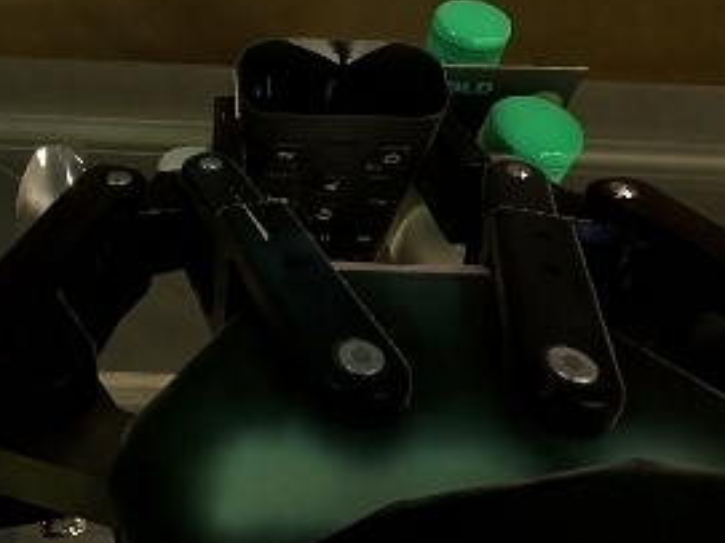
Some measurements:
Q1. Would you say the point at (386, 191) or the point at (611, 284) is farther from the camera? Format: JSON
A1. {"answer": "point at (386, 191)"}

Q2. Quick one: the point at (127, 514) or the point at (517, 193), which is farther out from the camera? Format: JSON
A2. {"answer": "point at (517, 193)"}

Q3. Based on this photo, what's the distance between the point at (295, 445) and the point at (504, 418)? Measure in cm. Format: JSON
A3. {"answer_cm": 2.6}

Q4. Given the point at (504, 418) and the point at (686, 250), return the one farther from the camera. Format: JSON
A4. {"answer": "point at (686, 250)"}

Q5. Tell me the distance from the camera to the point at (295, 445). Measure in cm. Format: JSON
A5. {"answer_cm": 7.3}

